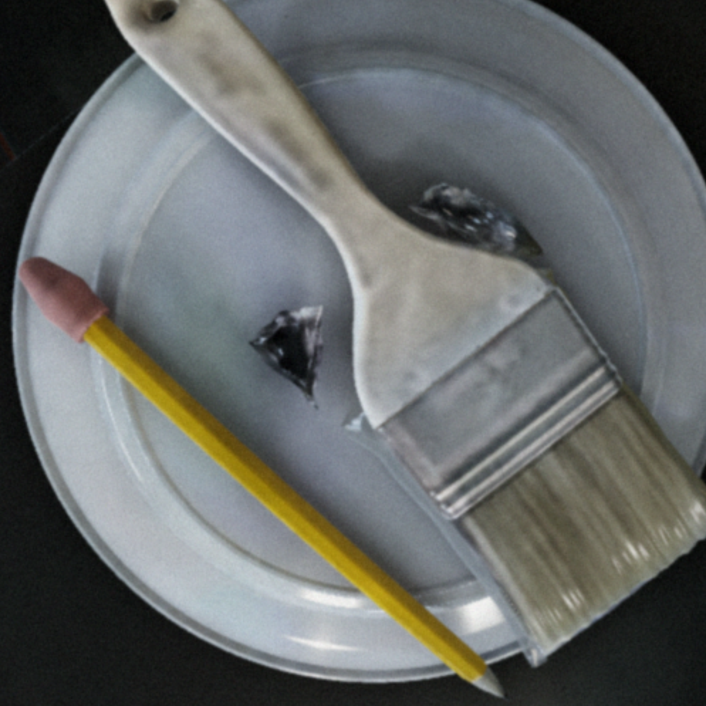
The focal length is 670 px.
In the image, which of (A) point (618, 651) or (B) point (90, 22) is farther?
(B) point (90, 22)

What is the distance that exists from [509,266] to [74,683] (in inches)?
6.68

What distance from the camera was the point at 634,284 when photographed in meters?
0.15

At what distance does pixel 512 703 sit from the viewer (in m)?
0.17

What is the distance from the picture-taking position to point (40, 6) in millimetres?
802

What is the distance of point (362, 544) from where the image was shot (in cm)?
15.4

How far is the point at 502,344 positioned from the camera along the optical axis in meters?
0.14

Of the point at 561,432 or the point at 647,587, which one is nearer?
the point at 561,432

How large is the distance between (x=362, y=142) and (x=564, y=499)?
0.09m

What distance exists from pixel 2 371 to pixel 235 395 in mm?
68

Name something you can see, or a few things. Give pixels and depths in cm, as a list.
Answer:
- yellow pencil (78, 307): 13.8 cm
- paint brush (607, 485): 14.0 cm

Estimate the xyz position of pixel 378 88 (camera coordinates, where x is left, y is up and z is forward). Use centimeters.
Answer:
(-0.6, 6.0, 14.2)

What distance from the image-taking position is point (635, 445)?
0.14 m

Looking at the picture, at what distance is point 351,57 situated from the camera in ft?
0.47

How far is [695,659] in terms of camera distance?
17.5 cm

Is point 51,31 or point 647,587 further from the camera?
point 51,31

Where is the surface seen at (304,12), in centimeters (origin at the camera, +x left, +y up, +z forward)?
(1.1, 8.3, 14.7)

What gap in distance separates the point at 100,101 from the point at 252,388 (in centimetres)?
8.2
